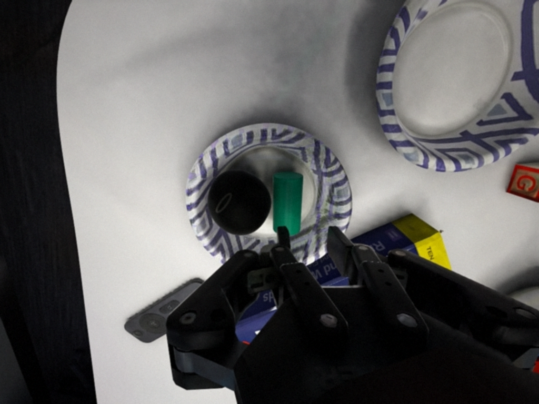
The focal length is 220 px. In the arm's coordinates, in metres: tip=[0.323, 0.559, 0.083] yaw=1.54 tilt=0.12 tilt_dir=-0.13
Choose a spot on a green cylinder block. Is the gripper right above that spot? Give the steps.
Green cylinder block: pixel (284, 184)
Where the gripper would land: (299, 212)
Offset right in the picture: about -0.016 m
Offset up in the picture: about 0.030 m
Picture right, in the arm's axes = (cos(yaw), sin(yaw)) = (cos(1.54), sin(1.54)) = (0.031, 1.000)
Picture up, in the arm's axes = (-sin(yaw), cos(yaw)) = (-1.000, 0.031)
Move = offset right * picture right + offset up * picture up = -0.016 * (0.031, 1.000) + 0.030 * (-1.000, 0.031) = (-0.030, -0.015) m
Goal = tip + move = (0.323, 0.559) + (-0.030, -0.015) = (0.293, 0.544) m
Length of the move = sqrt((-0.030)^2 + (-0.015)^2) = 0.034 m
Lined up (within 0.02 m)? 0.034 >= 0.02, so no
